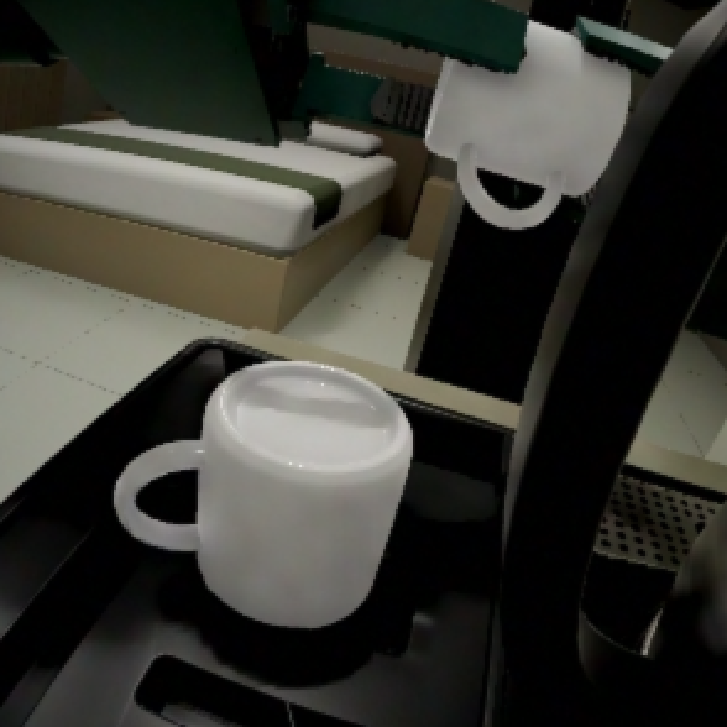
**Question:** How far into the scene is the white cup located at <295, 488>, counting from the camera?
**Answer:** 142 mm

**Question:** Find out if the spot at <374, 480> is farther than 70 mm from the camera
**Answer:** Yep

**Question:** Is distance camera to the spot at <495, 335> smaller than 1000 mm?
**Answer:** Yep

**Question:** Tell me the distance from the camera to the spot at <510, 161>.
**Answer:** 200 mm

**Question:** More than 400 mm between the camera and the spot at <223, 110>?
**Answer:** Nope

